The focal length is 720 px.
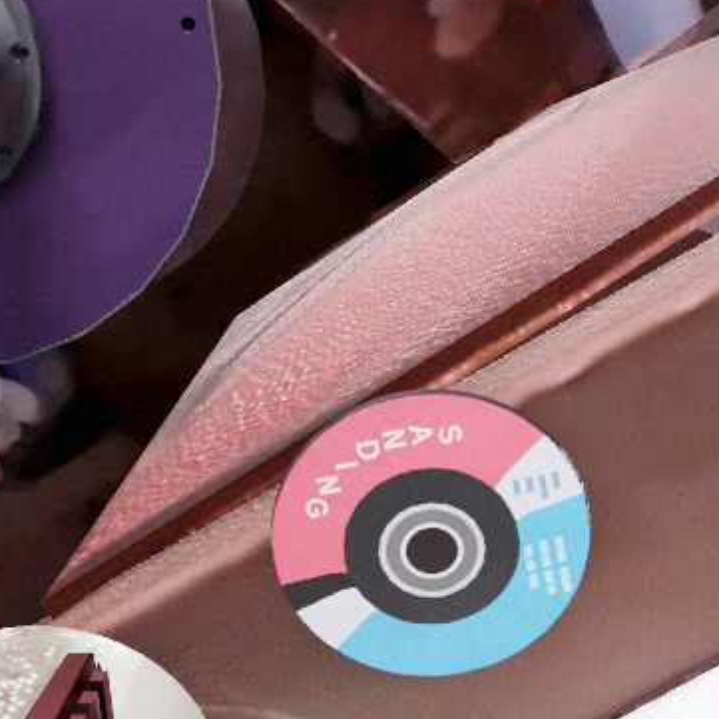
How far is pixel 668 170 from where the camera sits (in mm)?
344

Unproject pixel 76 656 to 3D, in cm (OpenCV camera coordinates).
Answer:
(-4.2, 4.4, 11.3)

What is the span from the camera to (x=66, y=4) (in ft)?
1.989

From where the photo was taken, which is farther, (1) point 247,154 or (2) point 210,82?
(1) point 247,154

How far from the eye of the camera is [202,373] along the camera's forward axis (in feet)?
1.461

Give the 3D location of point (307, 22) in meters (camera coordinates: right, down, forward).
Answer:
(-0.063, -0.408, 0.850)

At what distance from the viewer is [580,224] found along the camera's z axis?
337 mm

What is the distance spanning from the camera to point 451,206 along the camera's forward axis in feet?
1.758

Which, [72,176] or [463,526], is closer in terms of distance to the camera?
[463,526]

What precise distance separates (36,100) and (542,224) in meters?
0.475

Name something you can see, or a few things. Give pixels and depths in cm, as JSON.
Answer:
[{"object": "pinkish curved slab", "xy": [534, 222], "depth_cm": 39.4}]

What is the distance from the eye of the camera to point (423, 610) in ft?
0.702

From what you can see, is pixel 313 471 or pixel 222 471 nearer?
pixel 313 471

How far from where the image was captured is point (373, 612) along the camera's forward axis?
0.712 feet

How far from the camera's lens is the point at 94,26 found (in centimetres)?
61.1

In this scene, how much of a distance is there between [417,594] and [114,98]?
0.564 meters

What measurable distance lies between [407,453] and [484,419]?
2.3cm

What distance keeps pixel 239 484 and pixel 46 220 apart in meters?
0.506
